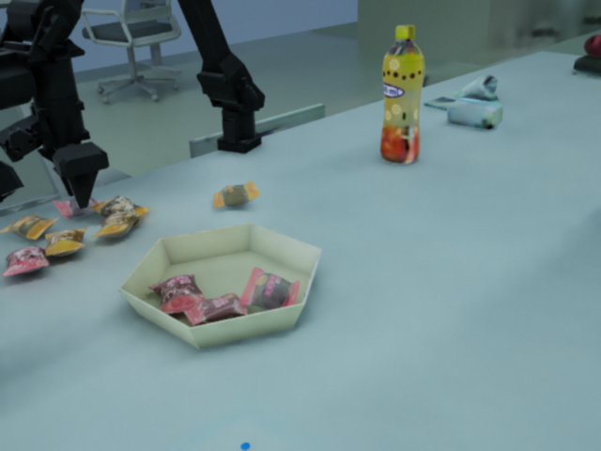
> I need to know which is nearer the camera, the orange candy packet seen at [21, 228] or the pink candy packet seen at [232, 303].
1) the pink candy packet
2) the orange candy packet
1
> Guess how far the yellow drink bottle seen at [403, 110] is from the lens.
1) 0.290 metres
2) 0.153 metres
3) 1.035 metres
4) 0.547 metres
3
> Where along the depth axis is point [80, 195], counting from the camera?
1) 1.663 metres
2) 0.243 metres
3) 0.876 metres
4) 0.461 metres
3
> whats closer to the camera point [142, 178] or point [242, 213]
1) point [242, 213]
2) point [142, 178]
1
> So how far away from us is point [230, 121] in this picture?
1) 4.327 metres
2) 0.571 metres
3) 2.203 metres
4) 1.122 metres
4
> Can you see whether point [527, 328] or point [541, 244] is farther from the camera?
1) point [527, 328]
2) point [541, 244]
2
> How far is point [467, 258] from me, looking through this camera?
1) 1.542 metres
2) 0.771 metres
2
